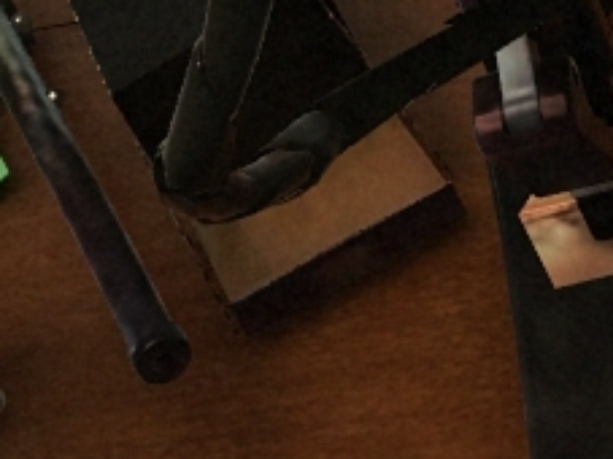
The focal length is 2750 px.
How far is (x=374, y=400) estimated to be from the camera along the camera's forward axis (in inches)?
34.35

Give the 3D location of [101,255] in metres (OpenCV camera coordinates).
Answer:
(-0.066, 0.008, 0.881)

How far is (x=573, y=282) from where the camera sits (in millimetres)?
823

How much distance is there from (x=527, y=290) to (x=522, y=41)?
0.151 meters

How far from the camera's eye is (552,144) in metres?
0.714

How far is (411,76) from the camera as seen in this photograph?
604 mm

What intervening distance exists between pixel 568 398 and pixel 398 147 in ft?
0.489

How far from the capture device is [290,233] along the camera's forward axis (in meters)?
0.934

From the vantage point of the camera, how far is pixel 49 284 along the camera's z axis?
3.178 feet

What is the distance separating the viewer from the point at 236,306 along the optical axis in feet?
2.936

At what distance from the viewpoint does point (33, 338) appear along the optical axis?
0.953 meters

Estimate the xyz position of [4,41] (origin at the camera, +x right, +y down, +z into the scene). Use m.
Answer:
(-0.108, -0.067, 0.985)

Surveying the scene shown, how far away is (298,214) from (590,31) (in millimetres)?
216
